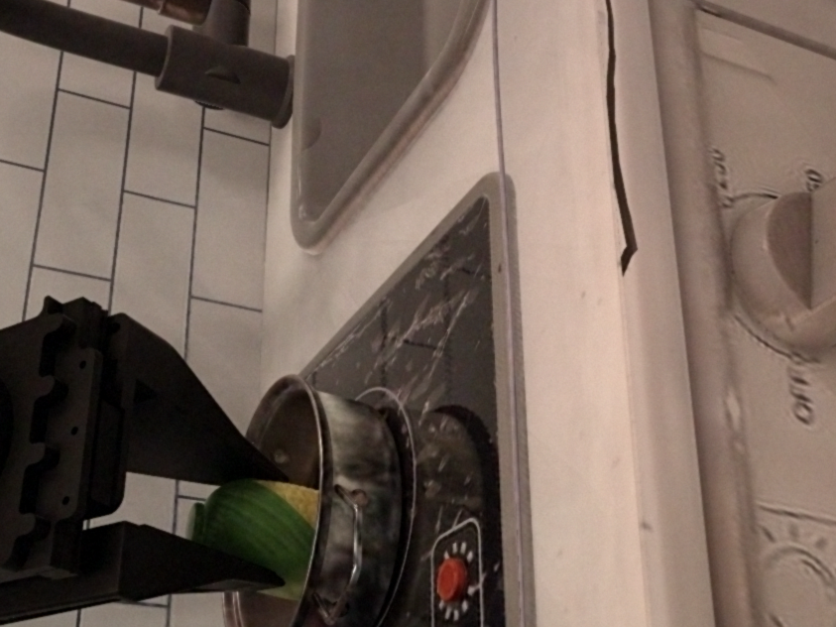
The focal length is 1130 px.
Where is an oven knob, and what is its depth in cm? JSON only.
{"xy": [800, 235], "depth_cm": 29.8}
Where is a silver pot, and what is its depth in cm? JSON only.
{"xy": [361, 490], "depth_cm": 34.4}
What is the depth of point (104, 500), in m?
0.303
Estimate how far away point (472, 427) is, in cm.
32.2
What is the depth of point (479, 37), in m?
0.371
